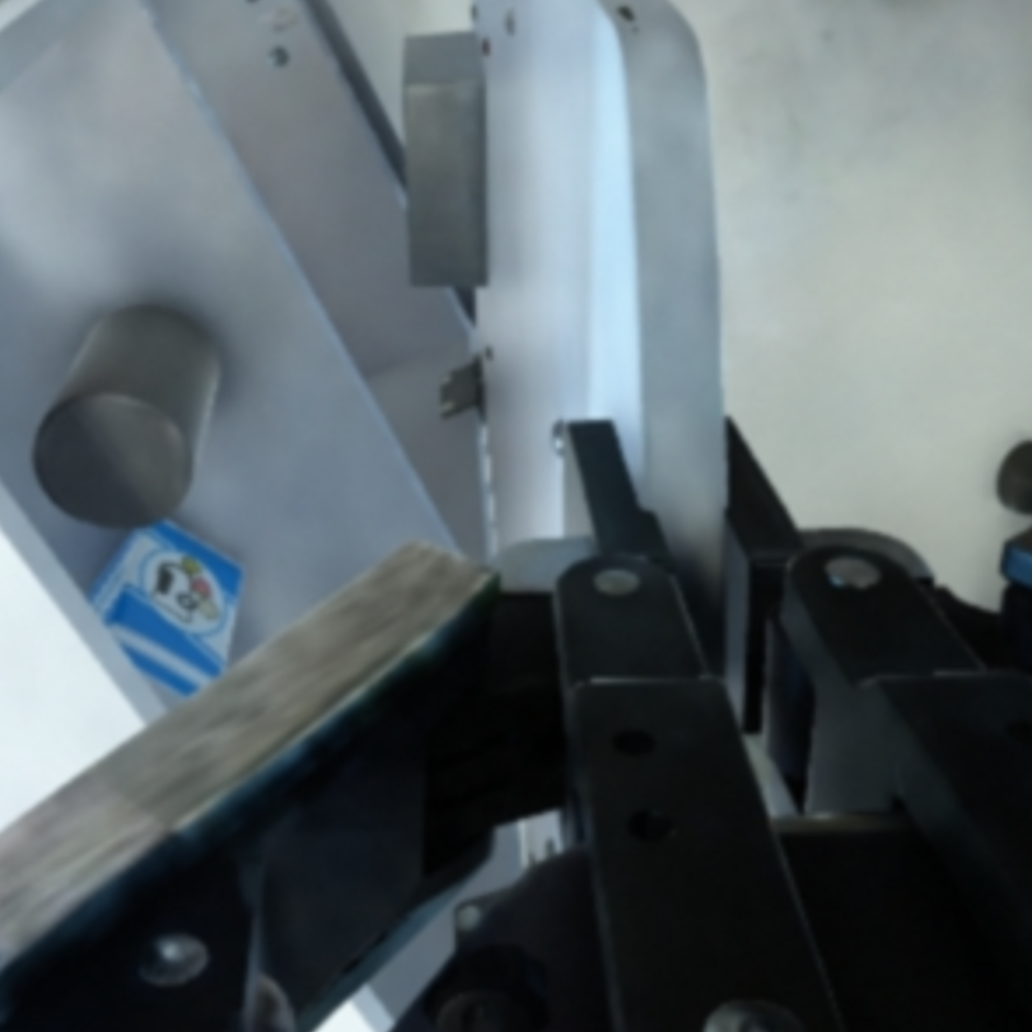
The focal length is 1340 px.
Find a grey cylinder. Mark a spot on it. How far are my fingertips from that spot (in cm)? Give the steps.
Where the fingertips would meet: at (645, 480), depth: about 17.2 cm
Grey cylinder: at (89, 460), depth: about 36.5 cm
Ahead = object depth - fingertip depth = 36.5 - 17.2 = 19.3 cm
Right of the fingertips: about -11.2 cm
Down from the fingertips: about 0.2 cm
Total distance = sqrt(ahead^2 + right^2 + down^2) = sqrt(19.3^2 + (-11.2)^2 + 0.2^2) = 22.3 cm
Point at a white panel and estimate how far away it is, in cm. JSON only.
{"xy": [585, 264], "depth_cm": 18.9}
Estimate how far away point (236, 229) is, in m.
0.398
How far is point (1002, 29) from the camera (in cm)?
95.1
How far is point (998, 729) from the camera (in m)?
0.097
